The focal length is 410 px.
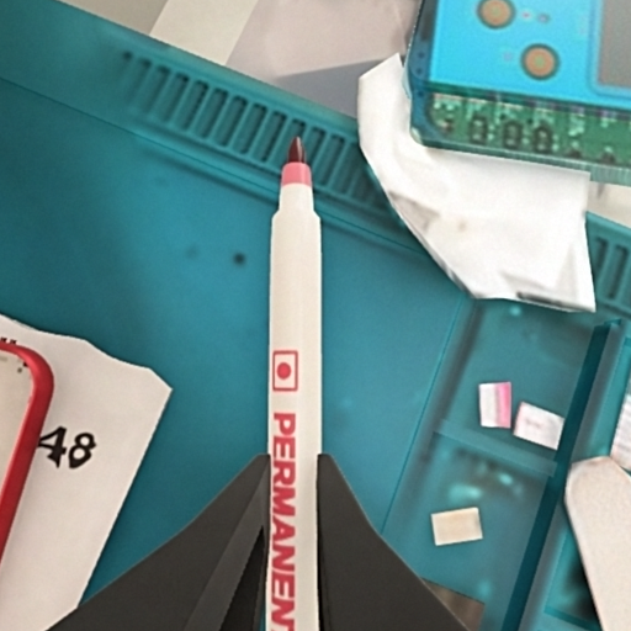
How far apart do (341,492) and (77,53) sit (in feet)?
0.489

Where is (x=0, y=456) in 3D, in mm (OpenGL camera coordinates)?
(-80, -37, -106)

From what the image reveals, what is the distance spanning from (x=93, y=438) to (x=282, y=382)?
0.184ft

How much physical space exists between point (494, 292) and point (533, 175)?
0.039 metres

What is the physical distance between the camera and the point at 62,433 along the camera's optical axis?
0.356 feet

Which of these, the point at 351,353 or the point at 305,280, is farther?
the point at 351,353

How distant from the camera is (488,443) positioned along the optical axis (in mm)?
110

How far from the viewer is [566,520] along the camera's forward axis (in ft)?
0.334

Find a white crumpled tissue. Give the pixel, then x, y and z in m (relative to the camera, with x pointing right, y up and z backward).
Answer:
[487, 229], at (0.047, 0.022, -0.111)

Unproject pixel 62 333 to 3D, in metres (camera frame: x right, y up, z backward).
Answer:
(-0.071, -0.006, -0.118)

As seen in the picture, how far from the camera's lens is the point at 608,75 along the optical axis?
0.120 meters

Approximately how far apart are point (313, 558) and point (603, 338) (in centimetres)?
9.5

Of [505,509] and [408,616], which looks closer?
[408,616]

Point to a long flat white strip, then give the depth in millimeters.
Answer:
[595,507], 100 millimeters

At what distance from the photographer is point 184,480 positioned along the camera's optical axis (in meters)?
0.111

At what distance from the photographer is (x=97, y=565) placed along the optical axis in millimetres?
108

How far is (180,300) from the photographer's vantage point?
4.70 inches

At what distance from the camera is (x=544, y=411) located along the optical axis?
0.110m
